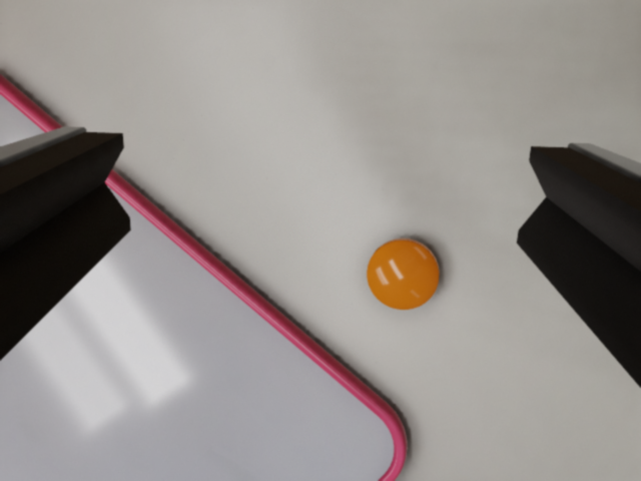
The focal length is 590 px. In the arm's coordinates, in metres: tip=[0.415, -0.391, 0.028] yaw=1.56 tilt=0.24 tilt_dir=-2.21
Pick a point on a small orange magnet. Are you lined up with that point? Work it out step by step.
Small orange magnet: pixel (405, 285)
Where the gripper would land: (382, 149)
Offset right in the picture ≈ 0.013 m
Offset up in the picture ≈ -0.054 m
Picture right, in the arm's axes = (cos(yaw), sin(yaw)) = (cos(1.56), sin(1.56)) = (0.011, 1.000)
Picture up, in the arm's axes = (-sin(yaw), cos(yaw)) = (-1.000, 0.011)
Move = offset right · picture right + offset up · picture up = 0.013 · (0.011, 1.000) + (-0.054) · (-1.000, 0.011) = (0.054, 0.012) m
Goal = tip + move = (0.415, -0.391) + (0.054, 0.012) = (0.469, -0.379) m
Length of the move = √(0.054² + 0.012²) = 0.055 m
Lined up (within 0.02 m)? 0.055 ≥ 0.02, so no
